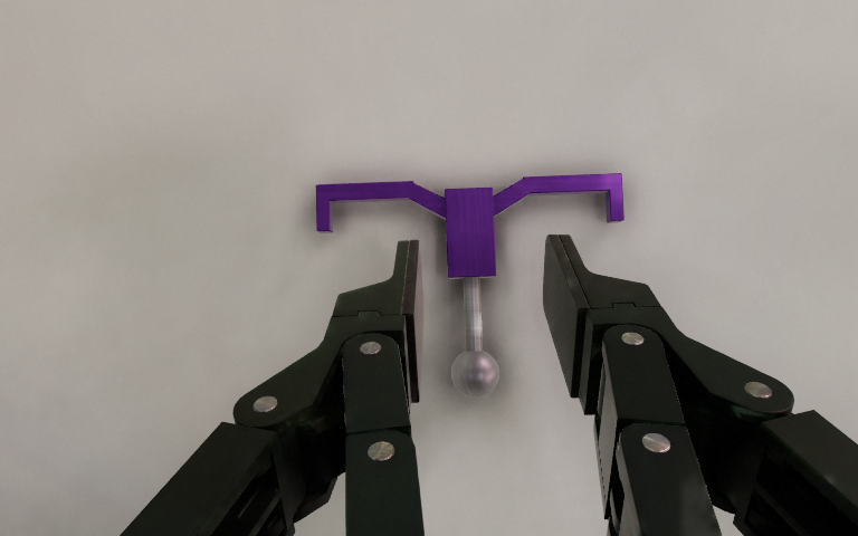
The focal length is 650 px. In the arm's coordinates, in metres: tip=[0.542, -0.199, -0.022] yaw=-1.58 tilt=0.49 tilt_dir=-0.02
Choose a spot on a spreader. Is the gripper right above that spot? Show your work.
Spreader: at (479, 207)
Where the gripper would land: (478, 270)
Gap right in the image ≈ 0.001 m
Gap up in the image ≈ 0.018 m
Image right, in the arm's axes = (cos(yaw), sin(yaw)) = (cos(-1.58), sin(-1.58)) = (-0.009, -1.000)
Image up, in the arm's axes = (-sin(yaw), cos(yaw)) = (1.000, -0.009)
Move = gap right · image right + gap up · image up = 0.001 · (-0.009, -1.000) + 0.018 · (1.000, -0.009) = (0.018, -0.001) m
Goal = tip + move = (0.542, -0.199) + (0.018, -0.001) = (0.560, -0.200) m
Length of the move = √(0.018² + (-0.001)²) = 0.018 m
Lined up (within 0.02 m)? 0.018 < 0.02, so yes
